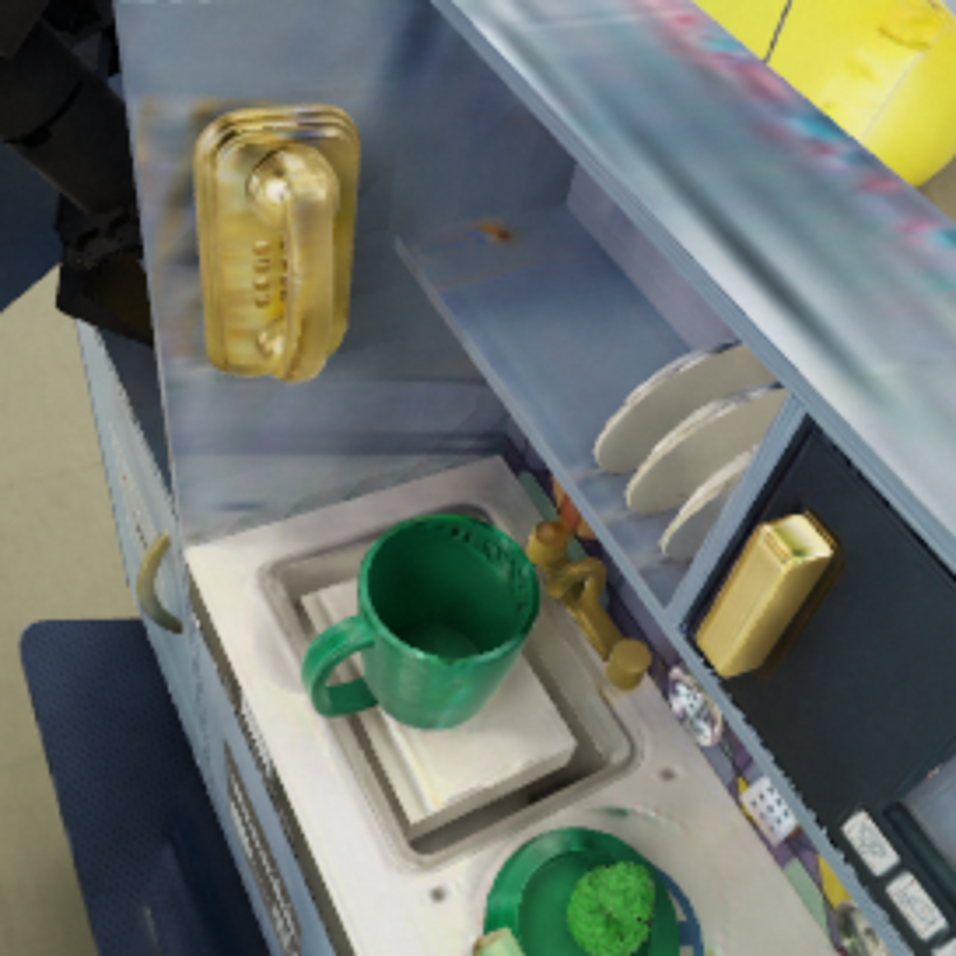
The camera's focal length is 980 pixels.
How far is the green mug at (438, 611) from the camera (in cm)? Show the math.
Actual span ≈ 12.1 cm
Endpoints: (380, 707), (491, 525)
Span in pixels = √((491 - 380)² + (707 - 525)²) = 213 px
Depth = focal length · actual span / span in pixels = 980 · 12.1 / 213 = 55.7 cm
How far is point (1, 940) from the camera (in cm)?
124.2
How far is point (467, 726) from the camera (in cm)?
58.0
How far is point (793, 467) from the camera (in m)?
0.302
